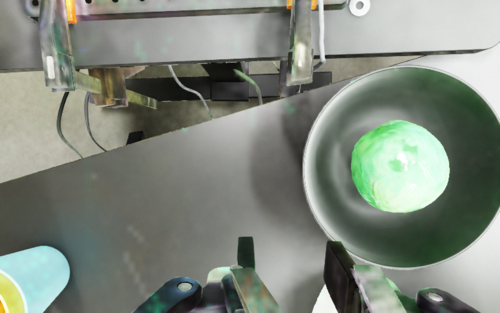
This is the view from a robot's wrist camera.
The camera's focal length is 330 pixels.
- Question for the scene: gripper goes 16cm ahead in its facing direction — is the green ball seen at x=401, y=164 still beyond it? Return a boolean.
- False
- Depth estimate for the white ring seen at x=366, y=7, please. [centimeters] Roughly is fine.
- Looks like 31cm.
- How far does the arm still need to advance before the fingertips are even with the blue cup seen at x=49, y=267, in centimeters? Roughly is fine.
- About 15cm along the axis.
- To aim the TCP right at the green ball seen at x=401, y=164, is that up or down in the image?
- It's up.
